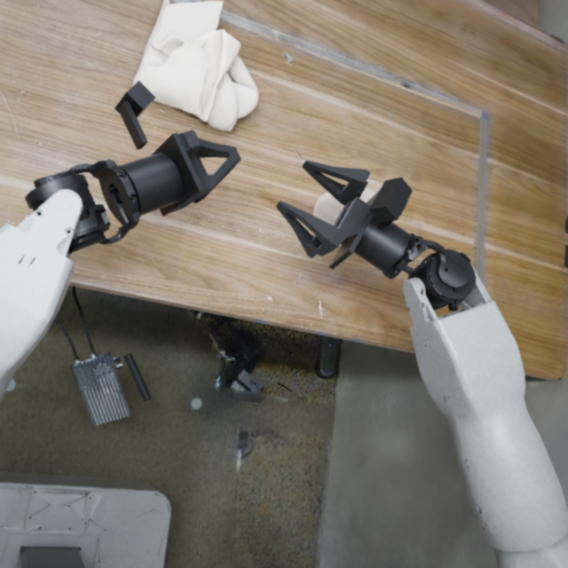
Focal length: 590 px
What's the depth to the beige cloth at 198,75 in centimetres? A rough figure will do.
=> The estimated depth of the beige cloth at 198,75 from the camera is 84 cm.
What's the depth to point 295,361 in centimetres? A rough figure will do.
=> Looking through the camera, point 295,361 is about 184 cm away.
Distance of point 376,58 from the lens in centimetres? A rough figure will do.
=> Seen from the camera, point 376,58 lies at a depth of 105 cm.
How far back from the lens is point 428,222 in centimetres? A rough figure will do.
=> Looking through the camera, point 428,222 is about 104 cm away.
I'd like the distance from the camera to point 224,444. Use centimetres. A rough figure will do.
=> Point 224,444 appears at a camera distance of 171 cm.
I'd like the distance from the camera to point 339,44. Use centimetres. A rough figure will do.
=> From the viewpoint of this photo, point 339,44 is 102 cm away.
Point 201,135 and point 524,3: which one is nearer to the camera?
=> Of the two, point 201,135 and point 524,3, the one nearest the camera is point 201,135.
